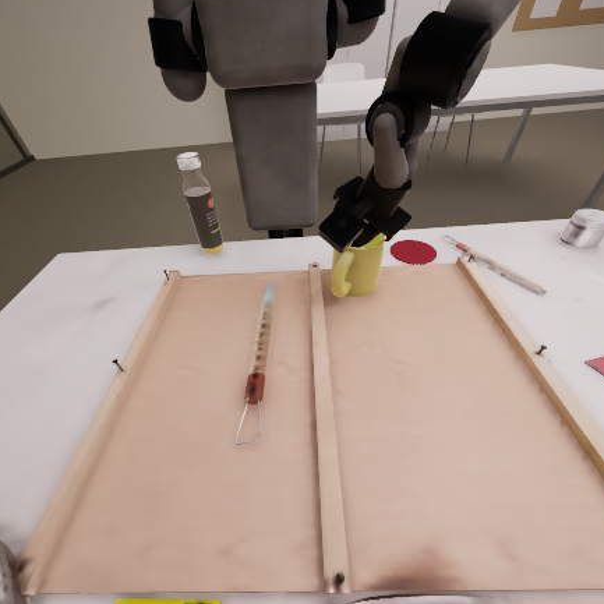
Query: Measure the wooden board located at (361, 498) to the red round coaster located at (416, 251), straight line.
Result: 0.471 meters.
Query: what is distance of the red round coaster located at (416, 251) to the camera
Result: 0.608 meters.
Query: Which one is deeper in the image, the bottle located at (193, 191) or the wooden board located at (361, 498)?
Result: The bottle.
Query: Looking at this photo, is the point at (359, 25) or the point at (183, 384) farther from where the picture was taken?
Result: The point at (359, 25).
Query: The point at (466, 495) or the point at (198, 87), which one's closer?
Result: The point at (466, 495).
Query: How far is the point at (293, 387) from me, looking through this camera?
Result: 0.374 meters.
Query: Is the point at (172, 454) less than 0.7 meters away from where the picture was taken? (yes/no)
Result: Yes.
